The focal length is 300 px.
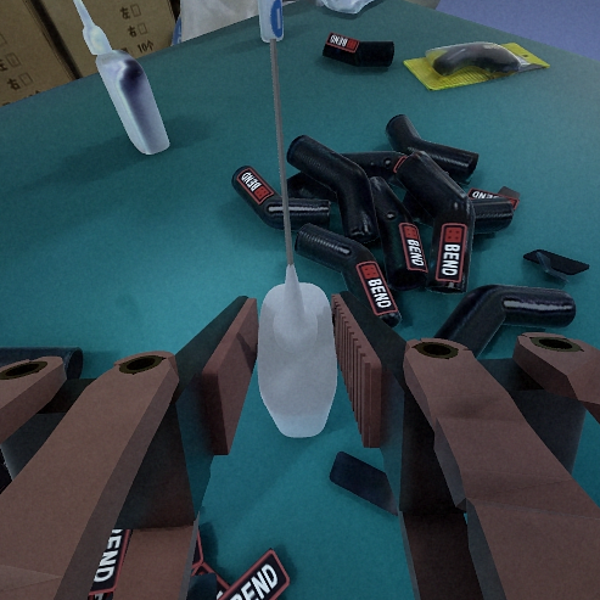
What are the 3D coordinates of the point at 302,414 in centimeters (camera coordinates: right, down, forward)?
(0.1, 3.7, 9.6)

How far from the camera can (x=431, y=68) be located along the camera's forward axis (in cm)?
33.4

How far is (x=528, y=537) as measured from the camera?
19 mm

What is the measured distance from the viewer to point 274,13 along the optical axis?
36.0 cm

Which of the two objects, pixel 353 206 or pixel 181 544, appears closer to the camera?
pixel 181 544

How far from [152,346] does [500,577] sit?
0.187 metres

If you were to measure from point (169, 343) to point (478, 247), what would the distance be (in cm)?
21.5

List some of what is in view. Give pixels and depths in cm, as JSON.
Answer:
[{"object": "yellow blister pack", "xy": [438, 66], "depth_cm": 31.8}, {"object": "white glue bottle", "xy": [300, 306], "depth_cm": 8.3}, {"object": "small black label", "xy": [548, 262], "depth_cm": 18.4}]

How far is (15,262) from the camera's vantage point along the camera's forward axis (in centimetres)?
20.9

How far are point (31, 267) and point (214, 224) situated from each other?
5.09 inches

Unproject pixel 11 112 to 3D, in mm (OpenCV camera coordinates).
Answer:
(-301, -195, 309)

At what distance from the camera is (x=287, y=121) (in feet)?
0.956

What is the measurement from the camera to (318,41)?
38.0 cm

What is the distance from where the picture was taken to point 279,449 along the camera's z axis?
14.7 centimetres

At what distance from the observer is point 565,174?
24.5cm

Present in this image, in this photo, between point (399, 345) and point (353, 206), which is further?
point (353, 206)

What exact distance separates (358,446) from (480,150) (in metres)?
0.269

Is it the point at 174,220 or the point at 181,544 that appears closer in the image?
the point at 181,544
